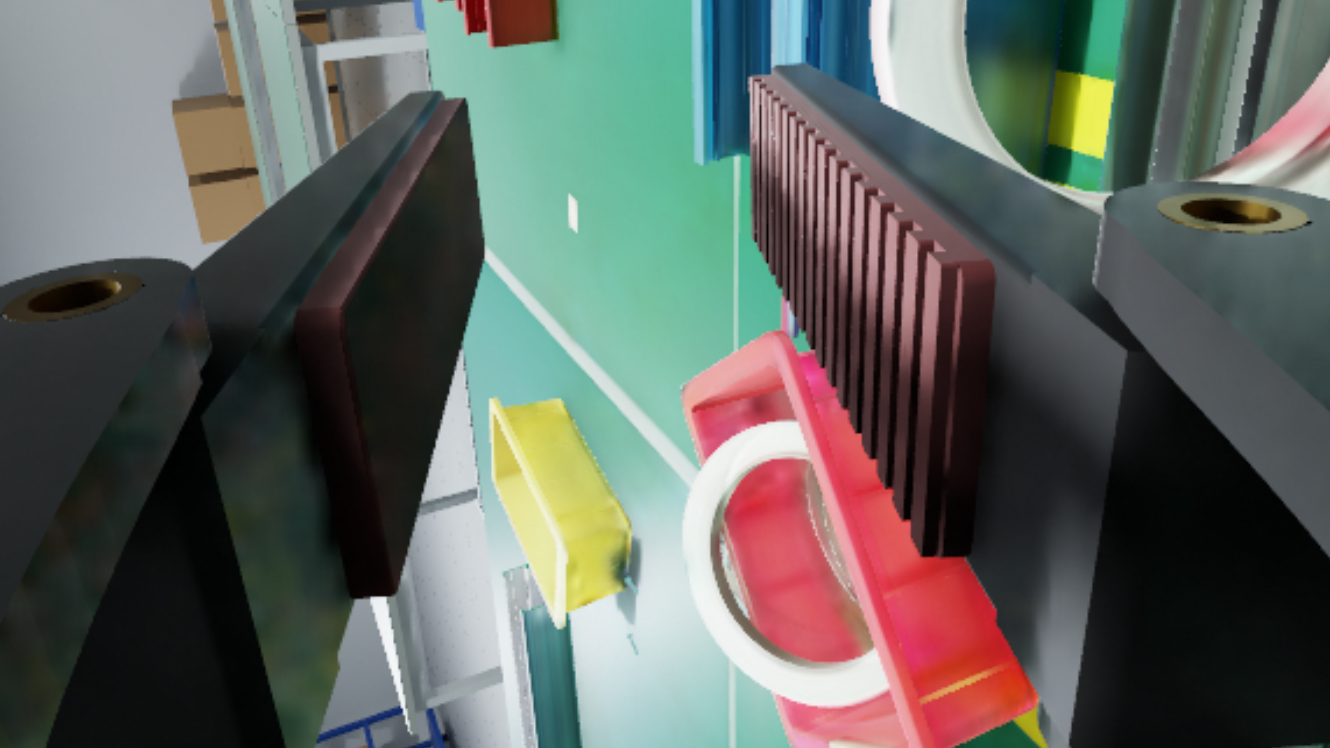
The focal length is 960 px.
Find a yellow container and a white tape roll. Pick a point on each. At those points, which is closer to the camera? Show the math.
Yellow container: at (560, 492), depth ~ 66.8 cm
White tape roll: at (751, 653), depth ~ 37.0 cm
Comparison: 37.0 < 66.8
Answer: white tape roll
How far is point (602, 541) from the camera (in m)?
0.648
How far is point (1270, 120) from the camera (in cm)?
20.3
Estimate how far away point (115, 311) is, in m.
0.043
